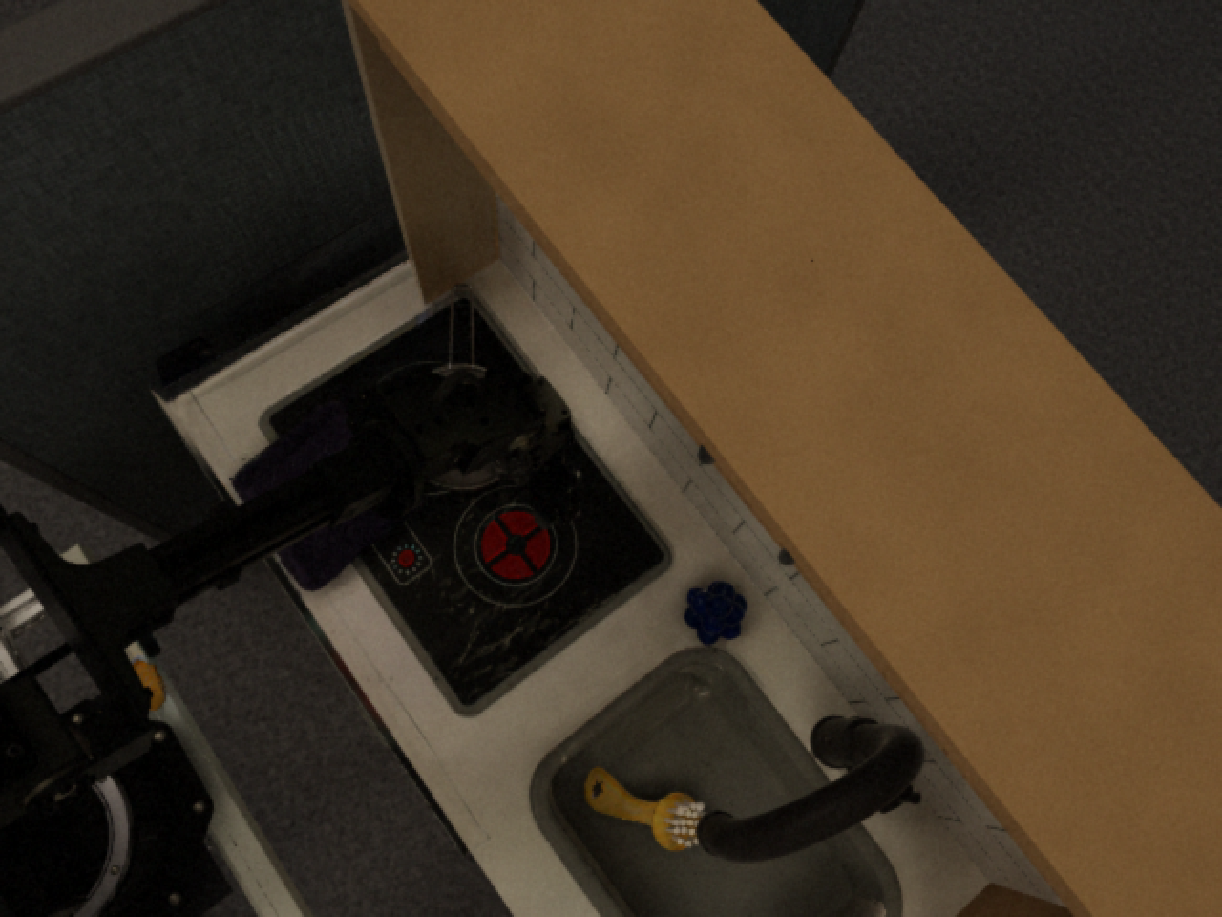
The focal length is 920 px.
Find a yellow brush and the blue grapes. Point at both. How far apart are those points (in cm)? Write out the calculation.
Yellow brush: at (682, 820), depth ≈ 68.1 cm
Blue grapes: at (718, 610), depth ≈ 65.3 cm
Offset in the image plane ≈ 16.2 cm
Depth offset = 68.1 − 65.3 = 2.8 cm
Distance = √(offset in the image plane² + depth offset²) = √(16.2² + 2.8²) = 16.4 cm
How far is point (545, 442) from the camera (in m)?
0.50
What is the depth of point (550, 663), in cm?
66.9
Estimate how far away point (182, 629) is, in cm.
126.6
